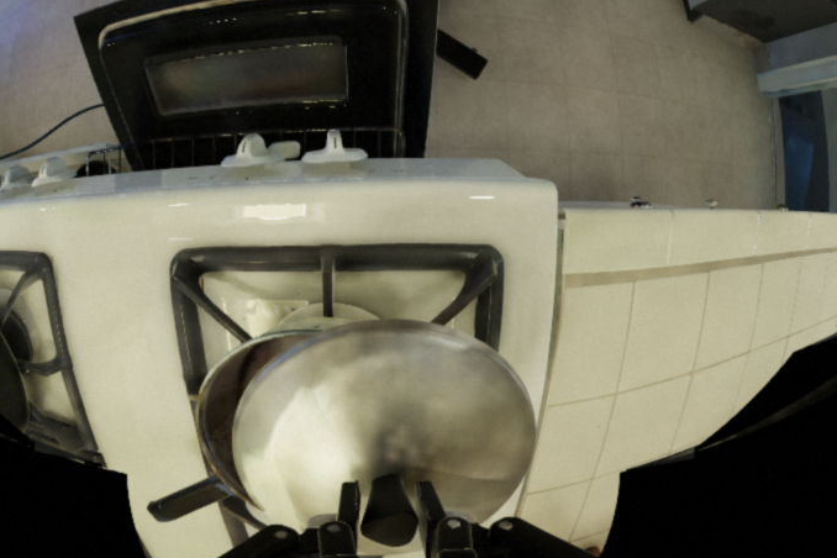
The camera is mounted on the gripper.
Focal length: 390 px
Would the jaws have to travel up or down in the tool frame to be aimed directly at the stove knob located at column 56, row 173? up
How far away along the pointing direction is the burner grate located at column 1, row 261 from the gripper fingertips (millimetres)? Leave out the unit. 118
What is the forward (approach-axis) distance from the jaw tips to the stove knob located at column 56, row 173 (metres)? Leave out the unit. 0.158
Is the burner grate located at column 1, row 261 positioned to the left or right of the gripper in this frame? left
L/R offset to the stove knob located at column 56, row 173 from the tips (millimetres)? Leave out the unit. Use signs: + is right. -354
